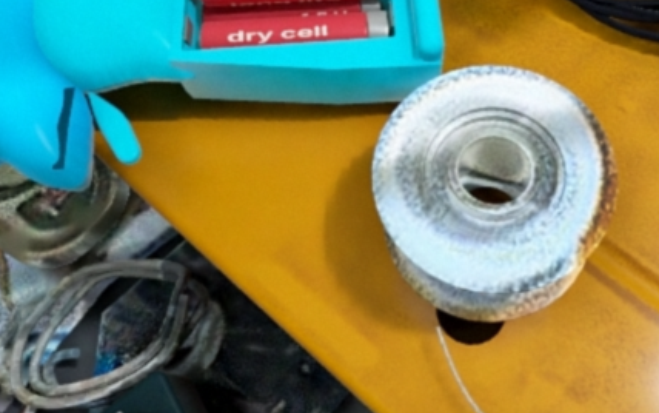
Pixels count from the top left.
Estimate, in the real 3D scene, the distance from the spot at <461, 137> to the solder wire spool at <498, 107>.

0.011 m

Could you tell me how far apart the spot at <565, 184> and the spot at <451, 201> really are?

0.026 m

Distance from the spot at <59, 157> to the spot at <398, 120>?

0.079 m

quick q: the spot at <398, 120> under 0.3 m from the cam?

yes

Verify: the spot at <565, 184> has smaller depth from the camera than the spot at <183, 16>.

yes

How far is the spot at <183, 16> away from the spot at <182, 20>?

0.002 m

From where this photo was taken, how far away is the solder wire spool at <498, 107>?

0.151 m

